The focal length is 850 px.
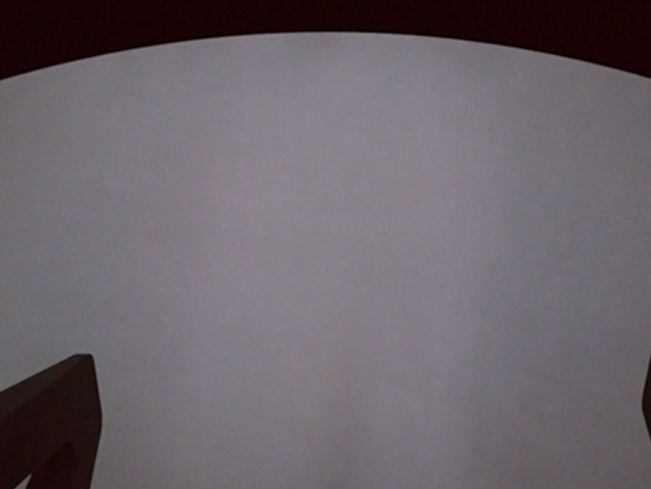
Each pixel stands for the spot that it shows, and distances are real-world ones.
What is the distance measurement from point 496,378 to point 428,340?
0.03 metres

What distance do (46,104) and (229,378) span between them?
0.14 meters

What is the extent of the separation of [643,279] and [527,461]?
8.1 cm

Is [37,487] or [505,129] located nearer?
[37,487]

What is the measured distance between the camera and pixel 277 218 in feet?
1.07

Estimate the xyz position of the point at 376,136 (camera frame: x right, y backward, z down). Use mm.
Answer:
(20, -339, -43)

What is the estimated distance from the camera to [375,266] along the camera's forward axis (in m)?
0.32

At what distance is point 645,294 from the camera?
31.1cm

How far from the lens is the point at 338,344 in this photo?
1.013 ft

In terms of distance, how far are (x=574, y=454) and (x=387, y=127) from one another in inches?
5.59

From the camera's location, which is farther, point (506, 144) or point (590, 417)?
point (506, 144)

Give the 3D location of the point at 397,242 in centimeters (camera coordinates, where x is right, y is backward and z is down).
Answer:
(2.7, -32.2, -0.1)

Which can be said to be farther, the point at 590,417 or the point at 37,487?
the point at 590,417

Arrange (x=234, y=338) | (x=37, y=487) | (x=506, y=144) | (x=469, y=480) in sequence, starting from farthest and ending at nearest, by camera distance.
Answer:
(x=506, y=144) > (x=234, y=338) > (x=469, y=480) > (x=37, y=487)

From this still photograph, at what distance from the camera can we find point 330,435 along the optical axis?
0.30 m

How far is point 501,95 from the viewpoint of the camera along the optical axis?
343mm

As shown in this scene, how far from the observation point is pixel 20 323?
31.6 centimetres

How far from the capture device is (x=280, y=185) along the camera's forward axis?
1.091 ft

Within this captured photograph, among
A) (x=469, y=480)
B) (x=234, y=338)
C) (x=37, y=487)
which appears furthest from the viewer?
(x=234, y=338)

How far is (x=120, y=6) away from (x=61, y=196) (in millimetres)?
332

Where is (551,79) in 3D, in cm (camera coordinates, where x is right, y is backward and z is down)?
(9.2, -34.5, -6.7)

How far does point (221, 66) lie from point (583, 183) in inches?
6.06

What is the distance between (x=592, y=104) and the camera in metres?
0.34
